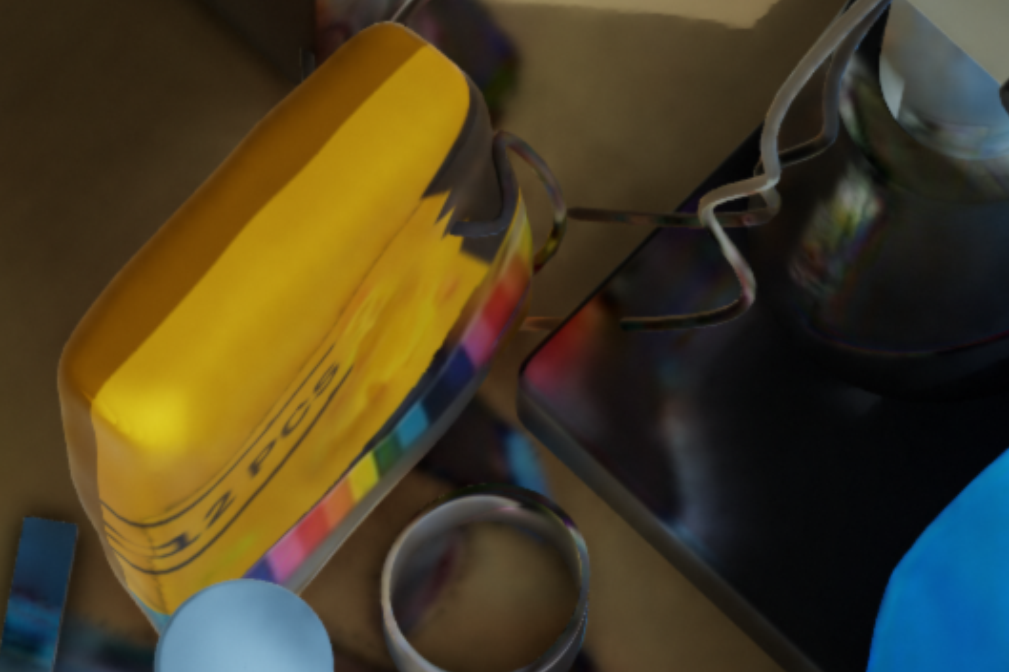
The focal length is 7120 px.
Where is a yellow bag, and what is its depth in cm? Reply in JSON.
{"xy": [258, 443], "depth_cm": 272.0}
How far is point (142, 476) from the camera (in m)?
2.683
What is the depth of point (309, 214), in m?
2.668
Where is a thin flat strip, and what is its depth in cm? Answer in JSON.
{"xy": [37, 545], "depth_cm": 286.7}
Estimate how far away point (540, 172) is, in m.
2.813
